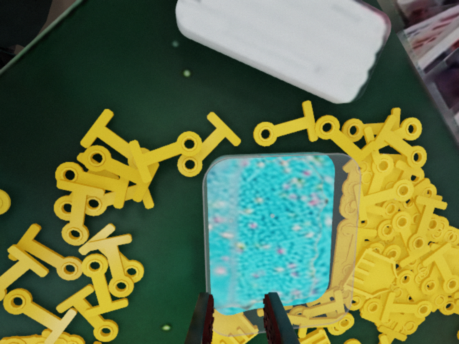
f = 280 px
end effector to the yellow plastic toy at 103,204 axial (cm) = 6.4
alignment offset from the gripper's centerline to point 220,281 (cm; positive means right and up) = -1.3, -1.9
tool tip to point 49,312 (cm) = 17.5
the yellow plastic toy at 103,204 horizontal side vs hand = left
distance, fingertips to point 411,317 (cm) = 23.5
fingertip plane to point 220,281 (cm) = 8.4
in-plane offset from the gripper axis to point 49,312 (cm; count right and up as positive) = -15.4, -4.0
